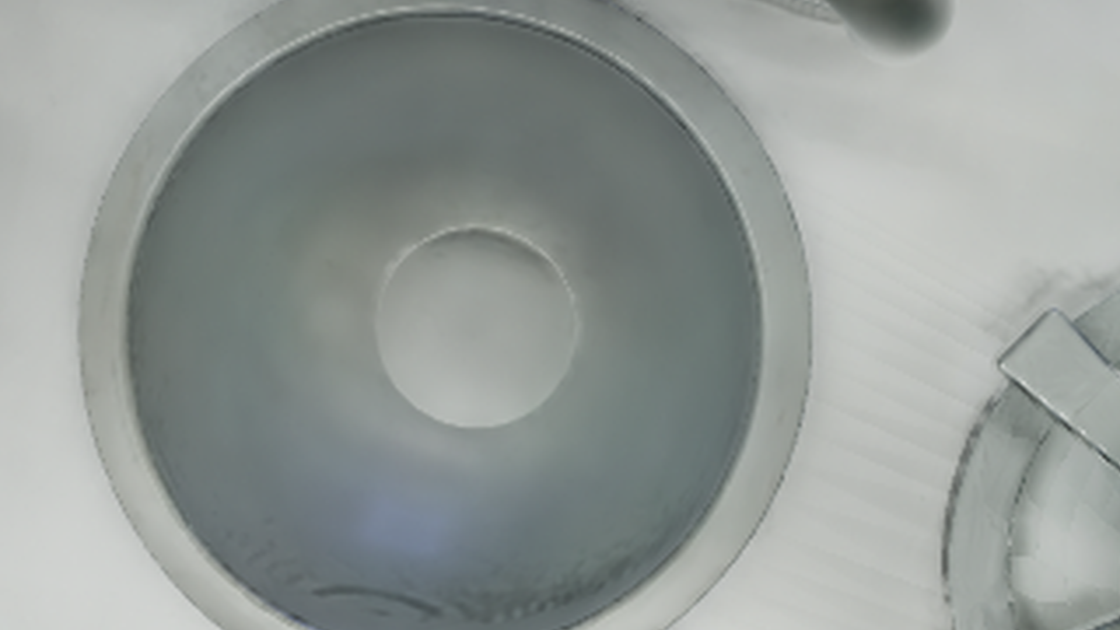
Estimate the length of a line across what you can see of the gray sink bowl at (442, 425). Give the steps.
Physical size ≈ 16.5 cm
Edges: (77, 334), (811, 334)
Apparent size = 811 - 77 = 734 px
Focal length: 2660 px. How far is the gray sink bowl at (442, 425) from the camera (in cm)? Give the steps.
Distance from the camera = focal length * physical size / apparent size = 2660 * 16.5 / 734 = 59.8 cm
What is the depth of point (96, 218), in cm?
60.5
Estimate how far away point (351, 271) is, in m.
0.66
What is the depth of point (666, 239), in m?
0.63
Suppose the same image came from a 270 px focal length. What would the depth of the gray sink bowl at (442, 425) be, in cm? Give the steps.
Distance from the camera = focal length * physical size / apparent size = 270 * 16.5 / 734 = 6.1 cm
